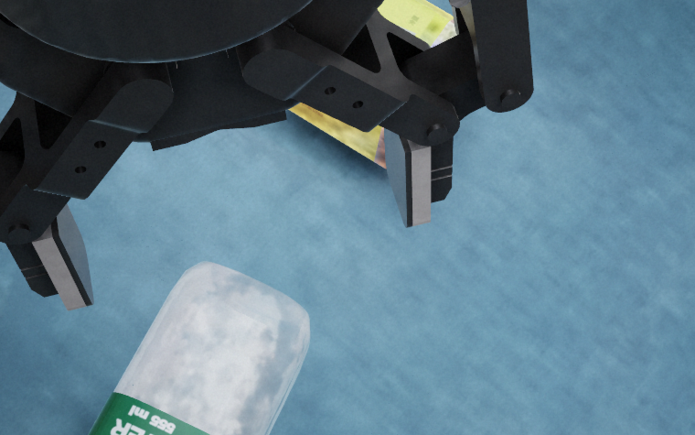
Query: Can you measure the surface at (16, 246) to the surface at (8, 345)?
Result: approx. 21.8 centimeters
Query: The surface at (362, 51) — depth?
Result: approx. 27.3 centimeters
Query: which one is more distant the surface at (431, 145) or the surface at (8, 345)
Result: the surface at (8, 345)
Query: depth from camera for the surface at (16, 246)
Result: approx. 29.0 centimeters
